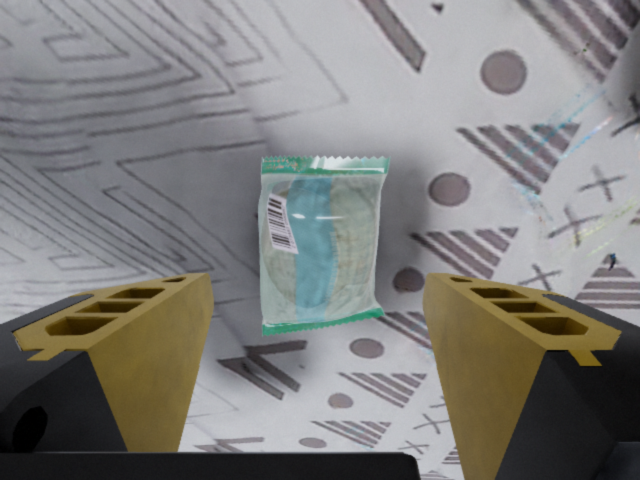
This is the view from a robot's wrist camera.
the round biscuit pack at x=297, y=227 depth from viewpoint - 13.0 centimeters
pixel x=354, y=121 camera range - 13.4 centimeters
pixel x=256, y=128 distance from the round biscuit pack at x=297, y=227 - 4.1 centimeters
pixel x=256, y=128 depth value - 13.8 centimeters
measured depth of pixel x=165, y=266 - 17.1 centimeters
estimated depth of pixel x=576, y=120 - 14.2 centimeters
